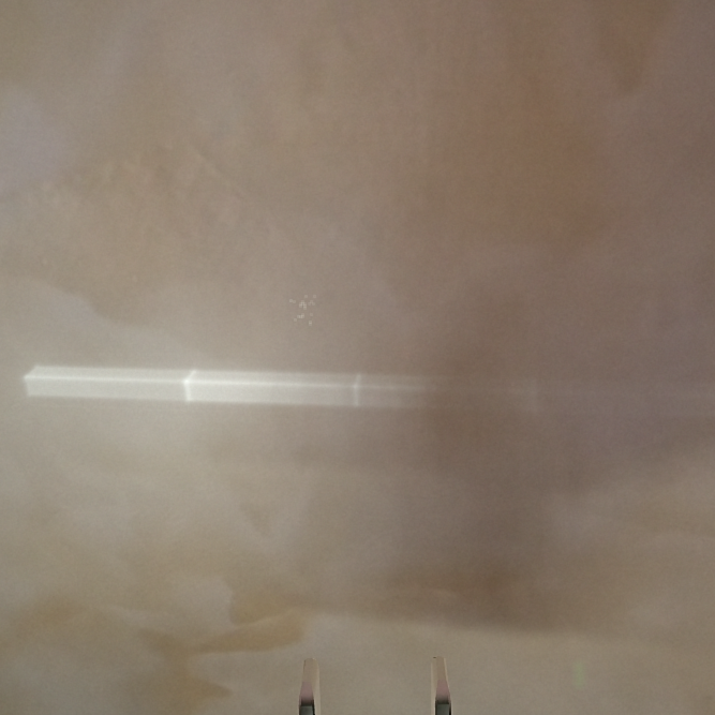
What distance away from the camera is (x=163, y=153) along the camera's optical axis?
0.346 feet

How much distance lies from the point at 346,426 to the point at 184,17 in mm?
58

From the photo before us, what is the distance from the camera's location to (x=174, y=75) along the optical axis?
0.10 meters

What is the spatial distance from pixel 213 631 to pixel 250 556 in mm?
19

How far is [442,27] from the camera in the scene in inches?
3.68

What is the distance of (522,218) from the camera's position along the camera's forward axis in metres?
0.10

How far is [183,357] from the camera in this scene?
119 mm

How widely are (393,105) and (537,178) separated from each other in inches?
0.76

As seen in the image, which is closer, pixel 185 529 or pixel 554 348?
pixel 554 348

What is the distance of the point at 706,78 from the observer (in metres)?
0.09

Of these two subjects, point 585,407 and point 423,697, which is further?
point 423,697

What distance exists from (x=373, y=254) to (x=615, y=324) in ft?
0.11

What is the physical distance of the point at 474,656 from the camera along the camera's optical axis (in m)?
0.14

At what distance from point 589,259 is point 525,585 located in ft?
0.18

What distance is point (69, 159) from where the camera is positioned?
0.11m

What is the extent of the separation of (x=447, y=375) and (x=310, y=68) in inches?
1.72

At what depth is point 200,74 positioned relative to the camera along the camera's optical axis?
10.0cm

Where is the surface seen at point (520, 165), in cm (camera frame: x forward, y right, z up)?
(9.9, 1.9, 2.3)

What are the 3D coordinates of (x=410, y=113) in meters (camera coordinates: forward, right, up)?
(0.099, 0.006, 0.029)

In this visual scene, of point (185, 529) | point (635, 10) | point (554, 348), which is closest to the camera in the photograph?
point (635, 10)

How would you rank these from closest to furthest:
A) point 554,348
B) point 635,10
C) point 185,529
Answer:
1. point 635,10
2. point 554,348
3. point 185,529

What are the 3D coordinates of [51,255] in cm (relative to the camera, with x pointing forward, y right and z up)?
(11.5, -4.1, 1.4)
